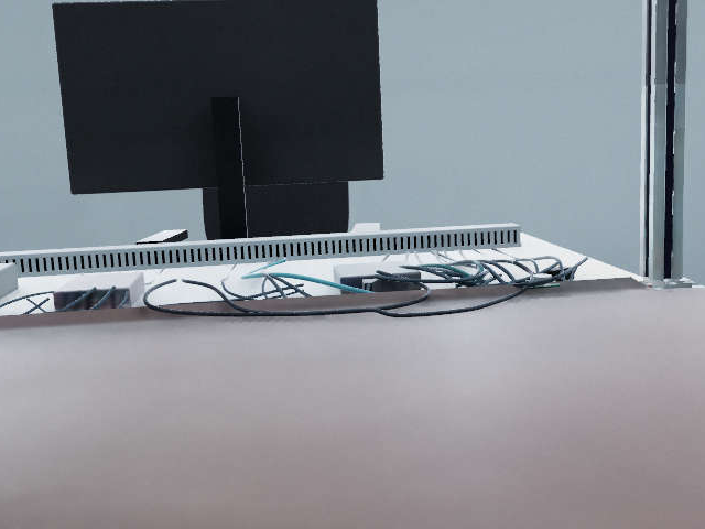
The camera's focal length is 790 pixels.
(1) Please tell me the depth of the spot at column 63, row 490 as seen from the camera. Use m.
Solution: 0.48m.
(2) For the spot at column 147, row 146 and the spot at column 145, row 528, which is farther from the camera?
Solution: The spot at column 147, row 146.
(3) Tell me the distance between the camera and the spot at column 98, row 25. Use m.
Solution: 1.45m.
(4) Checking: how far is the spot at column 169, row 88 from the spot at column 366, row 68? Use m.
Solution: 0.38m.
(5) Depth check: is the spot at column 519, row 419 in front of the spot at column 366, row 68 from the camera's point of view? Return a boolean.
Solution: True
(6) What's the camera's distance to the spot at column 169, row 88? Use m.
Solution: 1.48m.
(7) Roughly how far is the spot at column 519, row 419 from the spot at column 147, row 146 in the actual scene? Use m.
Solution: 1.12m.
